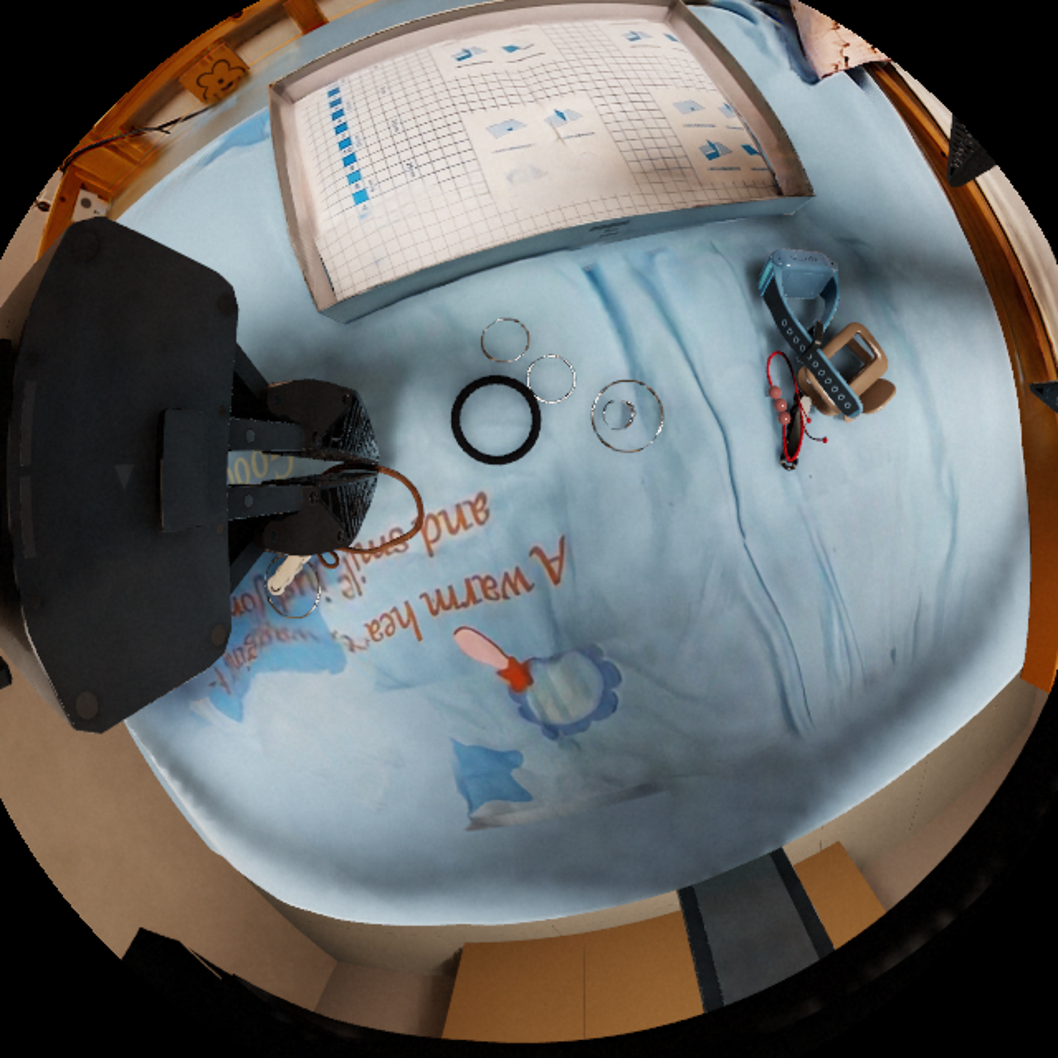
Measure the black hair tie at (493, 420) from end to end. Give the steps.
True size ≈ 5.4 cm
Edges: (451, 420), (541, 420)
Size in the image = 541 - 451 = 90 px
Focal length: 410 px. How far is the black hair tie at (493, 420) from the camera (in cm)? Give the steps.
Distance from the camera = focal length * true size / size in the image = 410 * 5.4 / 90 = 24.6 cm
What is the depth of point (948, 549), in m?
0.198
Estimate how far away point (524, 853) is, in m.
0.263
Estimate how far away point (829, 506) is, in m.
0.224
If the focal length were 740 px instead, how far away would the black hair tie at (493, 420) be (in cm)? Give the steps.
Distance from the camera = focal length * true size / size in the image = 740 * 5.4 / 90 = 44.4 cm
